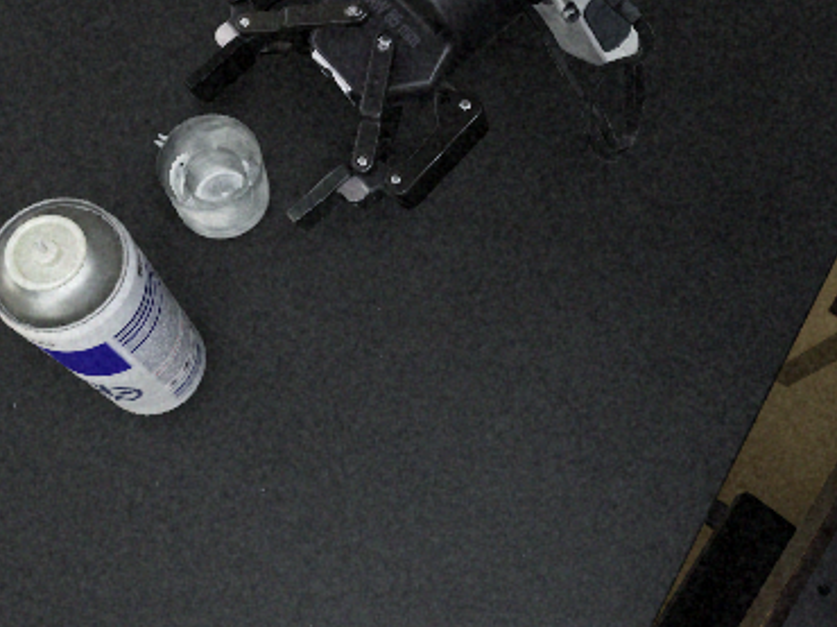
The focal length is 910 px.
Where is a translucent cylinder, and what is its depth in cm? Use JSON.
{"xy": [234, 202], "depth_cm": 50.7}
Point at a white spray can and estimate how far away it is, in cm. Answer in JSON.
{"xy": [46, 284], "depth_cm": 34.7}
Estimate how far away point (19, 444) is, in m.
0.503
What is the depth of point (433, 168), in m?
0.421
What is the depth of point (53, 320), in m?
0.354
